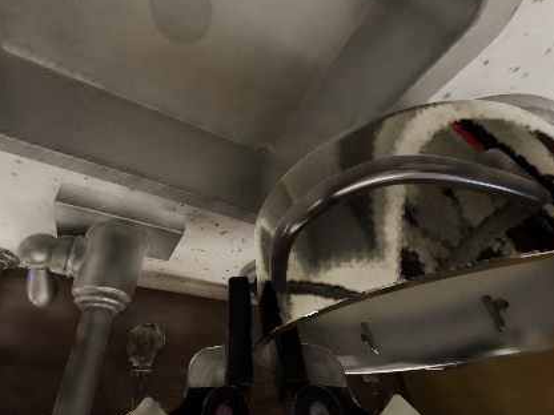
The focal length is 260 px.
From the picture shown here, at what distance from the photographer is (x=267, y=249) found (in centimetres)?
9.5

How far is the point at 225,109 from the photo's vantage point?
0.21m

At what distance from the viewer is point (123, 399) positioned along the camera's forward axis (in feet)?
0.72

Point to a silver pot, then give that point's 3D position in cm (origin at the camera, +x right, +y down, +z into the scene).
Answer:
[390, 266], at (2.2, 1.3, 6.0)

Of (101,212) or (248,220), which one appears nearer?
(101,212)

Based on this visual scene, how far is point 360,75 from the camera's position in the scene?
181 mm

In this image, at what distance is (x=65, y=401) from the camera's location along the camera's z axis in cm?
11.3

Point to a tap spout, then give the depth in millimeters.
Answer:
[81, 390], 118 millimeters

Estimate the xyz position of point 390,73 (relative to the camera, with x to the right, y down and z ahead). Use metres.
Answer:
(0.057, -0.071, 0.163)

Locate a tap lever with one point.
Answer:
(37, 253)

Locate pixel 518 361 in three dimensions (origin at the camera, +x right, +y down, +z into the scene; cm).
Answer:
(28.7, 19.4, 37.0)

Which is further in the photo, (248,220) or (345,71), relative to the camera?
(248,220)

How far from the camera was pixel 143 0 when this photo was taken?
6.05 inches

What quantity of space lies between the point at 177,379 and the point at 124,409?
2.25 inches

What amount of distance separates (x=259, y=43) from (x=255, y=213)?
118mm

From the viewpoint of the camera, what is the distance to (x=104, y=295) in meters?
0.14

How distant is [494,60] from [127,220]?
0.737ft

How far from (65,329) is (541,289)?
0.35m

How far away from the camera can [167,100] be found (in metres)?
0.20

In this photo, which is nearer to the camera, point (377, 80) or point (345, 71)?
point (377, 80)
